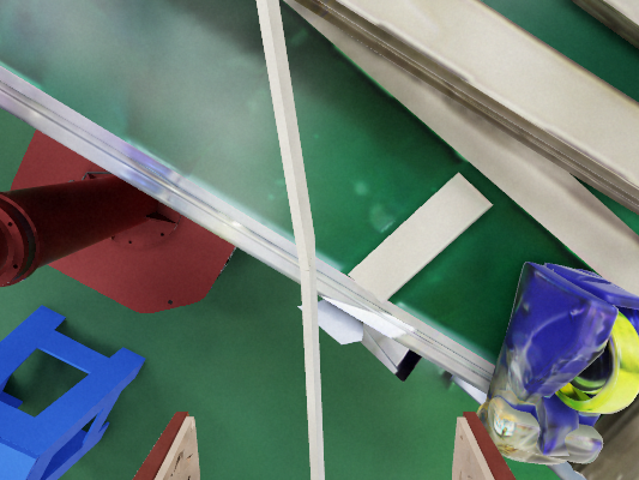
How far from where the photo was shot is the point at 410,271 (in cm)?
40.5

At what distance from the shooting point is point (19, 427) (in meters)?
1.035

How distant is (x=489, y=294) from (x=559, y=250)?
8.1 centimetres

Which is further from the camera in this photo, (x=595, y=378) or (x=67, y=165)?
(x=67, y=165)

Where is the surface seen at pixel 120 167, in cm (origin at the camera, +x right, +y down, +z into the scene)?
(-18.8, -6.9, 39.0)

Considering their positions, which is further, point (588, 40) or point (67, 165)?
point (67, 165)

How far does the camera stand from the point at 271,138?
382 millimetres

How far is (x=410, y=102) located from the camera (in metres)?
0.369

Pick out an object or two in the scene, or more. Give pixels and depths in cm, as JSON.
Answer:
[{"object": "blue tape dispenser", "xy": [537, 401], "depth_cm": 37.7}, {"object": "short strip", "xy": [441, 227], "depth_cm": 39.4}, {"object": "long cardboard strip", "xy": [291, 174], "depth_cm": 13.4}]

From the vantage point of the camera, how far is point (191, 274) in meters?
1.106

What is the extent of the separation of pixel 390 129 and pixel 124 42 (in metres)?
0.250

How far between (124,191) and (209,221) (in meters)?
0.596

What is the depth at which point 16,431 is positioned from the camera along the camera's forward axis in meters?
1.024

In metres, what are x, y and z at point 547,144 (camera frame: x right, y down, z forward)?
(0.196, -0.082, 0.344)

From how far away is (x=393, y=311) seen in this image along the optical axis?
419 mm

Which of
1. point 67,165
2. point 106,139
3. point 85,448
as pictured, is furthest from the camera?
point 85,448

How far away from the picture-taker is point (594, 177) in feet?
1.156

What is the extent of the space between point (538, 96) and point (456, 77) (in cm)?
6.4
